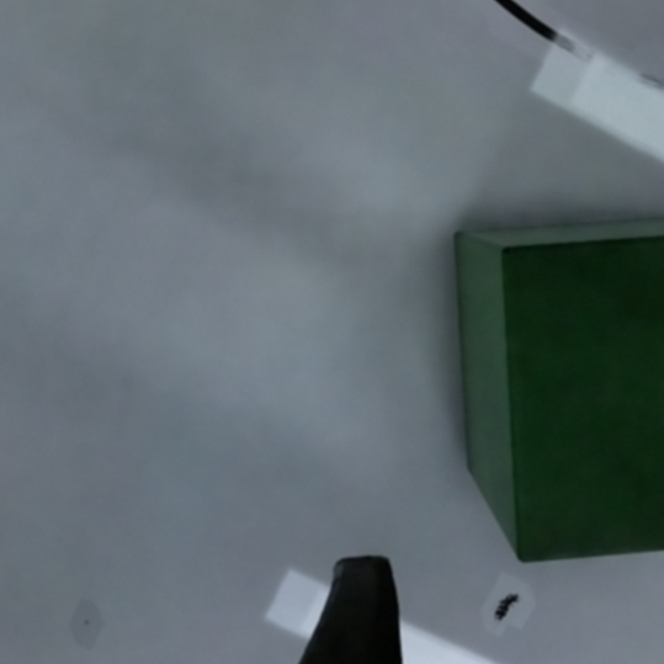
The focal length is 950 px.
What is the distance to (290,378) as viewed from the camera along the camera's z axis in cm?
19.5

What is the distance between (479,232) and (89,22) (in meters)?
0.086

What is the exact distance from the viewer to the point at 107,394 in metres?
0.195

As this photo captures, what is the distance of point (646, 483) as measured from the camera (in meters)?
0.147

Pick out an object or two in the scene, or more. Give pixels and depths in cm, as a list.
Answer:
- green cube [569, 350]: 14.4 cm

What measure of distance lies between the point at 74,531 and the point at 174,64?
98 millimetres

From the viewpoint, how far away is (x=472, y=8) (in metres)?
0.183

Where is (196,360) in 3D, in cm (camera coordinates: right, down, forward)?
(-2.8, 0.6, 19.4)

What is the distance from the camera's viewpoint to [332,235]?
0.190 m

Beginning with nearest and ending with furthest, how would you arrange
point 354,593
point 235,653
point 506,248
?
point 354,593
point 506,248
point 235,653

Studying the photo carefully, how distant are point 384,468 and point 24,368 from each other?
3.01 inches

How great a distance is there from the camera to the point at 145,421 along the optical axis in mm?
196

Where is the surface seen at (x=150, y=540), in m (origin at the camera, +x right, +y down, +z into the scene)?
(-0.038, 0.043, 0.201)

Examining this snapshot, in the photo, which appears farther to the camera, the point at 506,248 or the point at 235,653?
the point at 235,653

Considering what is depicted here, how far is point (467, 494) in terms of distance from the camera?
199 millimetres

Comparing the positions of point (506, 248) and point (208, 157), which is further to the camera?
point (208, 157)

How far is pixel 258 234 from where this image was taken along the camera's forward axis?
190 mm

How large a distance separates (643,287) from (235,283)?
83 millimetres
